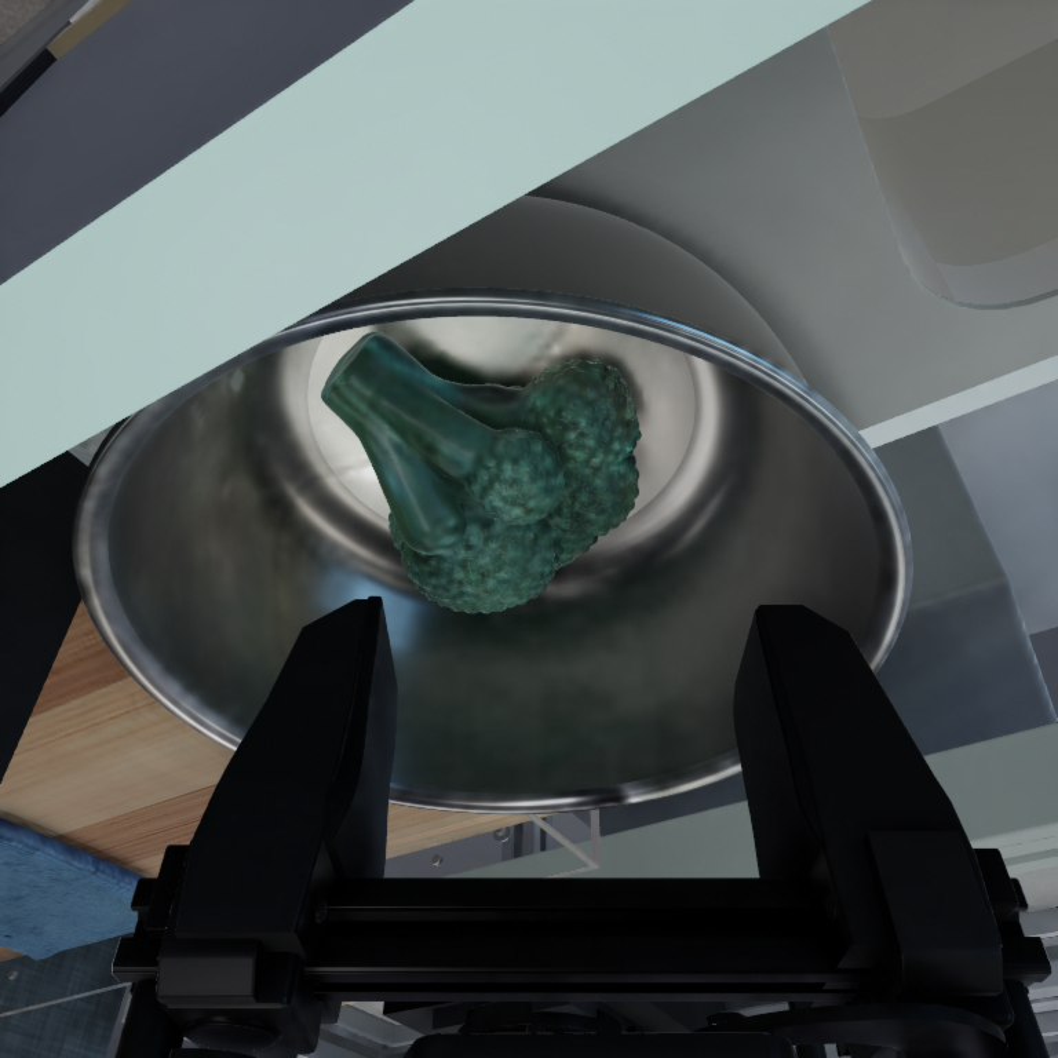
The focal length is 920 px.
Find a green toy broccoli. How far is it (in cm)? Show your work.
Position in the image: (488, 507)
Endpoints: (385, 497), (625, 380)
Span in pixels = √((625 - 385)² + (497 - 380)²) = 267 px
True span ≈ 4.3 cm
Depth = focal length × true span / span in pixels = 920 × 4.3 / 267 = 14.8 cm
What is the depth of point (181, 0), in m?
0.140
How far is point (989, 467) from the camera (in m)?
0.656
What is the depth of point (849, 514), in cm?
13.6
